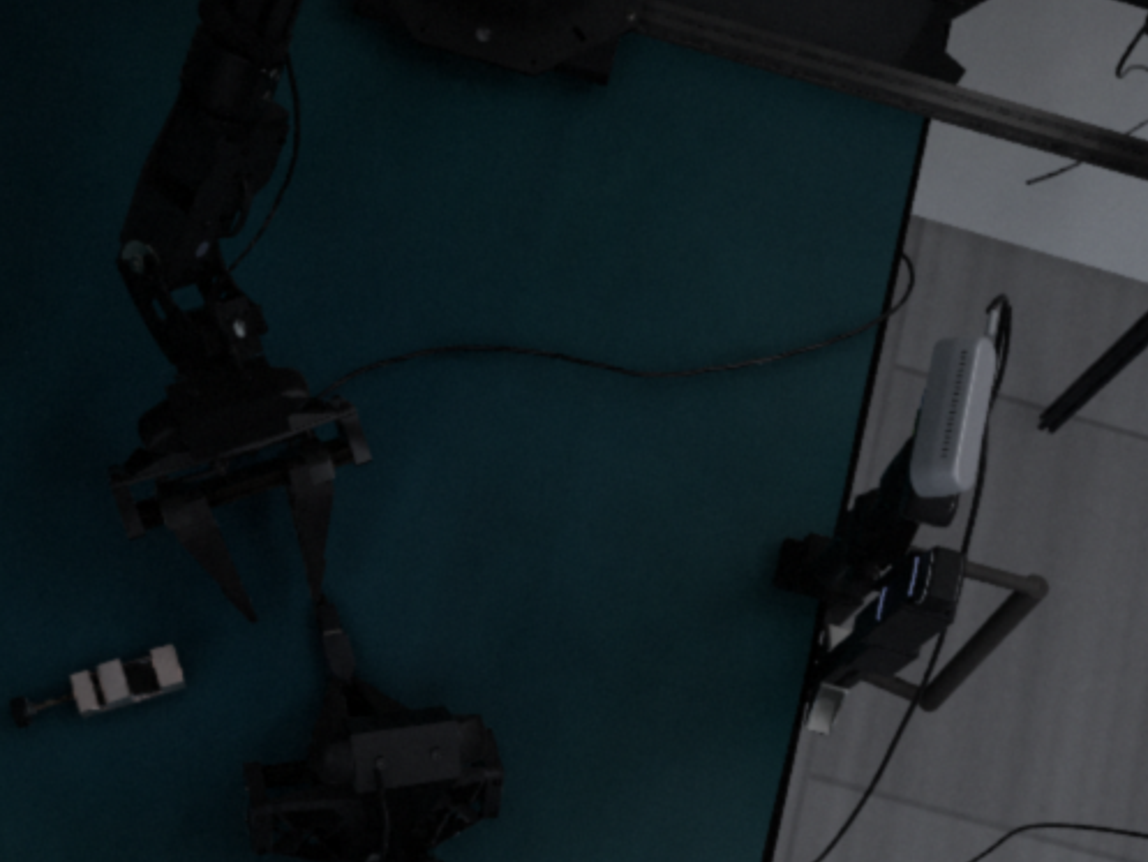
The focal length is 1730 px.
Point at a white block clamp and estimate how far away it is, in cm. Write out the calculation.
Pixel: (158, 669)
Edges: (11, 714), (179, 665)
Apparent size = √((179 - 11)² + (714 - 665)²) = 175 px
Physical size ≈ 10.3 cm
Distance from the camera = focal length × physical size / apparent size = 1730 × 10.3 / 175 = 101.8 cm
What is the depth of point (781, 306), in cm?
120.8
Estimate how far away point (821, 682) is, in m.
1.115
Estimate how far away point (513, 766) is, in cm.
109.9
